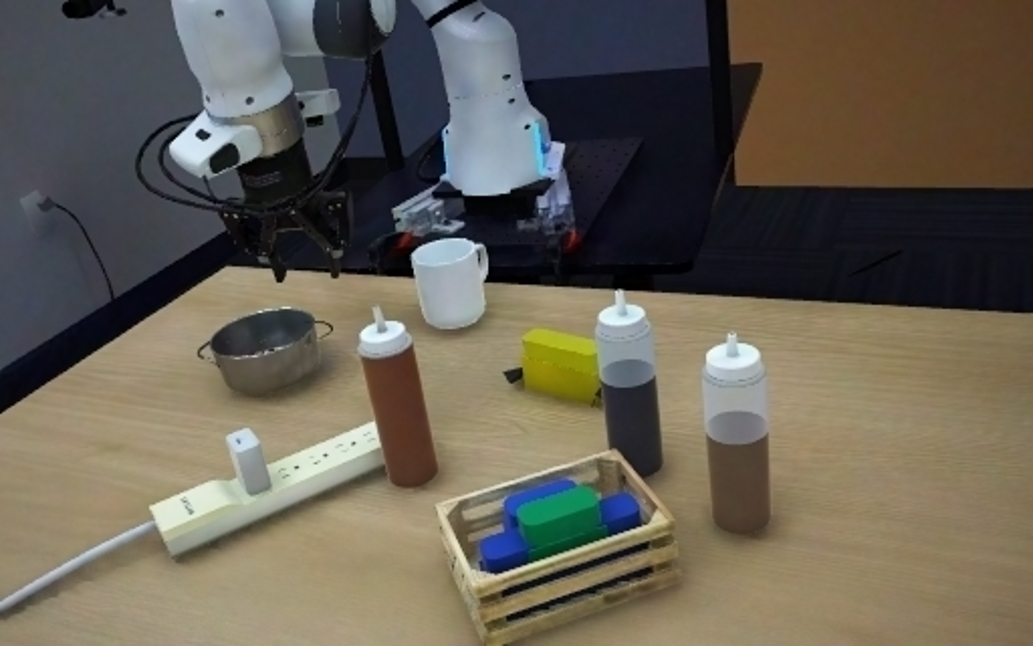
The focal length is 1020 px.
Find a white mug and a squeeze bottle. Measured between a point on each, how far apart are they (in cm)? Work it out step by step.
White mug: at (463, 299), depth ~ 120.5 cm
Squeeze bottle: at (404, 424), depth ~ 91.1 cm
Difference in the image plane ~ 12.3 cm
Depth difference = 120.5 - 91.1 = 29.4 cm
Distance = sqrt(difference in the image plane**2 + depth difference**2) = sqrt(12.3**2 + 29.4**2) = 31.9 cm
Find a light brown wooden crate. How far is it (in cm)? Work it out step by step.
Location: (485, 586)
Edge pixels: (455, 579), (666, 508)
Size in pixels = sqrt((666 - 455)**2 + (579 - 508)**2) = 223 px
Real size ~ 16.7 cm
Distance = focal length * real size / size in pixels = 1020 * 16.7 / 223 = 76.4 cm
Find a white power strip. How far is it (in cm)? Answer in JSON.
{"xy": [200, 503], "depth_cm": 90.7}
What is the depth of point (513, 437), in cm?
99.8
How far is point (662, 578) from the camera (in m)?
0.774
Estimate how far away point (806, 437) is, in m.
0.930
